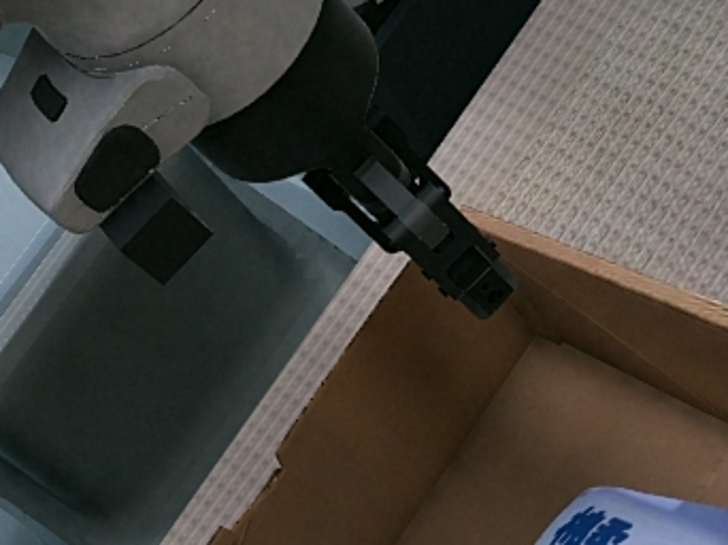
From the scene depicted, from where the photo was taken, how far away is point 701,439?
0.963 m

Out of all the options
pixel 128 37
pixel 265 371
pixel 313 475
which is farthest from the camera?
pixel 265 371

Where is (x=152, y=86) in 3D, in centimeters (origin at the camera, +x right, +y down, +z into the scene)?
(-6.9, -6.0, 68.2)

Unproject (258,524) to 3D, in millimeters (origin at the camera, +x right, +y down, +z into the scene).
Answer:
(-47, 112, 935)

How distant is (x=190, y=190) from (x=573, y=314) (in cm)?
33.8

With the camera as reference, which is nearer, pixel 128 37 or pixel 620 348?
pixel 128 37

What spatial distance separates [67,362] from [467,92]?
0.946 ft

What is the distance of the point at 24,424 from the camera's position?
120.5cm

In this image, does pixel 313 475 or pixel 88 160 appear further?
pixel 313 475

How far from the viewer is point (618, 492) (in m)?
0.868

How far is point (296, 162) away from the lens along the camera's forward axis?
73.6 cm

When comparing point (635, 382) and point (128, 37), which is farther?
point (635, 382)

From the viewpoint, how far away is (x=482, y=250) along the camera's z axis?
76.8cm

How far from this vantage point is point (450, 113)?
126.4cm

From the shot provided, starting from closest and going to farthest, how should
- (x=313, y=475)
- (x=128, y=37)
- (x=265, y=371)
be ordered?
(x=128, y=37) → (x=313, y=475) → (x=265, y=371)

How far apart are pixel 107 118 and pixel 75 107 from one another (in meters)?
0.017

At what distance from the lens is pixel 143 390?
4.133ft

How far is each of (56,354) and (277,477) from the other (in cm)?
30.2

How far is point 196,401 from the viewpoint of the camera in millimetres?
1295

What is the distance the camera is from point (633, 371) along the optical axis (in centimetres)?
98.9

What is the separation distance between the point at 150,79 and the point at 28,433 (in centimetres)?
56.6

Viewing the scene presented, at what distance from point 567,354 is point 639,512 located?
18.0cm

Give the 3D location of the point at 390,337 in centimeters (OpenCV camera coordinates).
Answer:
(1.2, 3.0, 96.0)
